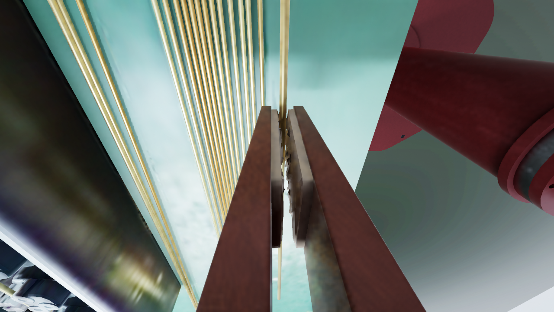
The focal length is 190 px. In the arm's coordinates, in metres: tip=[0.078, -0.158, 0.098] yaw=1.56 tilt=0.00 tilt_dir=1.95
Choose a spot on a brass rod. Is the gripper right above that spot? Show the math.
Brass rod: pixel (241, 131)
Going straight down, the gripper lands at: (278, 97)
Offset right in the picture ≈ -0.025 m
Offset up in the picture ≈ -0.020 m
Picture right, in the arm's axes = (cos(yaw), sin(yaw)) = (cos(1.56), sin(1.56)) = (0.011, 1.000)
Picture up, in the arm's axes = (-sin(yaw), cos(yaw)) = (-1.000, 0.011)
Move = offset right × picture right + offset up × picture up = -0.025 × (0.011, 1.000) + (-0.020) × (-1.000, 0.011) = (0.020, -0.025) m
Target = tip + move = (0.078, -0.158) + (0.020, -0.025) = (0.098, -0.183) m
Length of the move = √(0.020² + (-0.025)²) = 0.032 m
Lined up (within 0.02 m)? 0.032 ≥ 0.02, so no
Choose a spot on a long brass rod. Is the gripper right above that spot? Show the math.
Long brass rod: pixel (82, 50)
Going straight down, the gripper lands at: (278, 97)
Offset right in the picture ≈ -0.101 m
Offset up in the picture ≈ 0.026 m
Picture right, in the arm's axes = (cos(yaw), sin(yaw)) = (cos(1.56), sin(1.56)) = (0.011, 1.000)
Picture up, in the arm's axes = (-sin(yaw), cos(yaw)) = (-1.000, 0.011)
Move = offset right × picture right + offset up × picture up = -0.101 × (0.011, 1.000) + 0.026 × (-1.000, 0.011) = (-0.027, -0.101) m
Target = tip + move = (0.078, -0.158) + (-0.027, -0.101) = (0.051, -0.259) m
Length of the move = √((-0.027)² + (-0.101)²) = 0.105 m
Lined up (within 0.02 m)? 0.105 ≥ 0.02, so no
